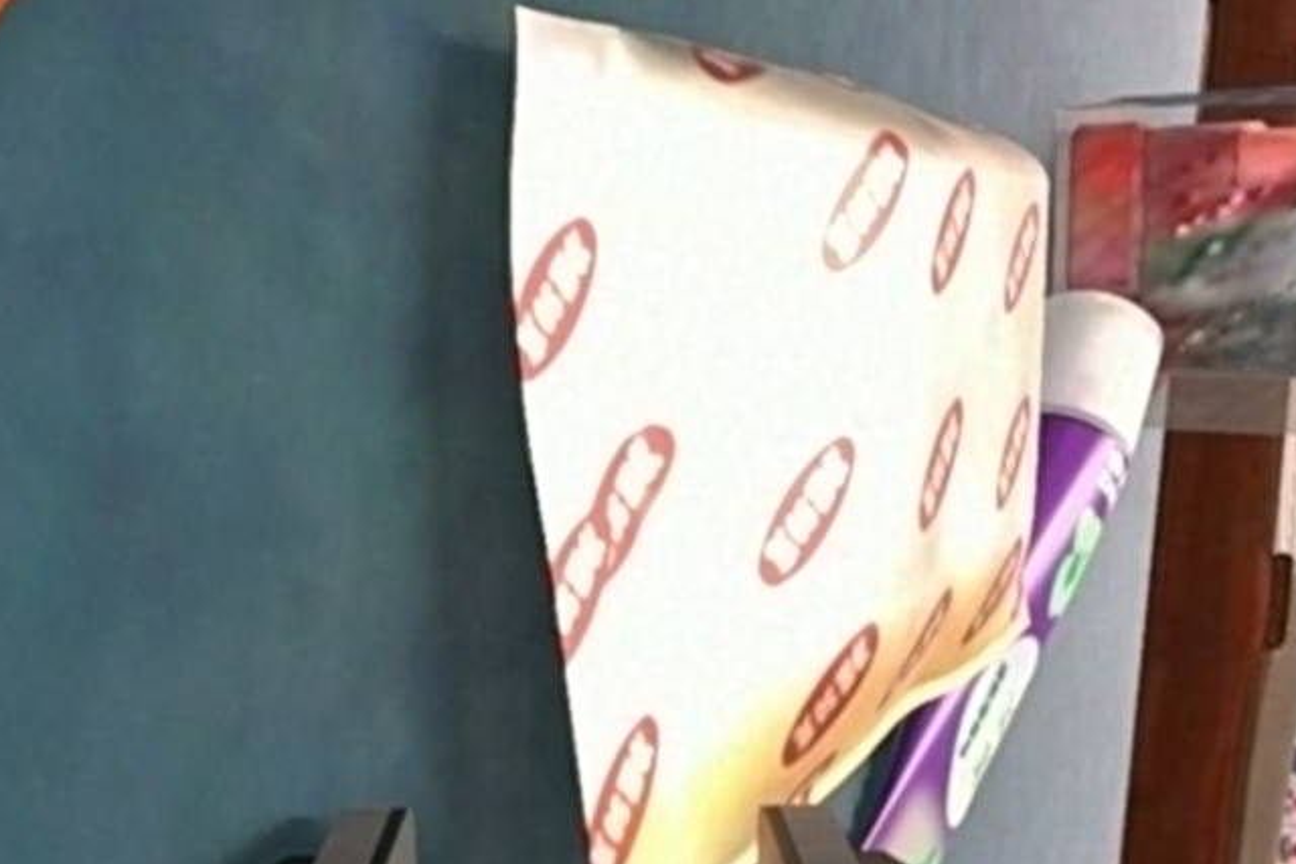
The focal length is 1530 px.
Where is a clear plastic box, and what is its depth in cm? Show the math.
Pixel: (1256, 260)
Endpoints: (1264, 432), (1276, 87)
Apparent span = √((1276 − 1264)² + (432 − 87)²) = 345 px
Real span ≈ 9.1 cm
Depth = focal length × real span / apparent span = 1530 × 9.1 / 345 = 40.4 cm
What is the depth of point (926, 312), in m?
0.205
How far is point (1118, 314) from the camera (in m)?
0.351
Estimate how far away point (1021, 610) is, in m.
0.288
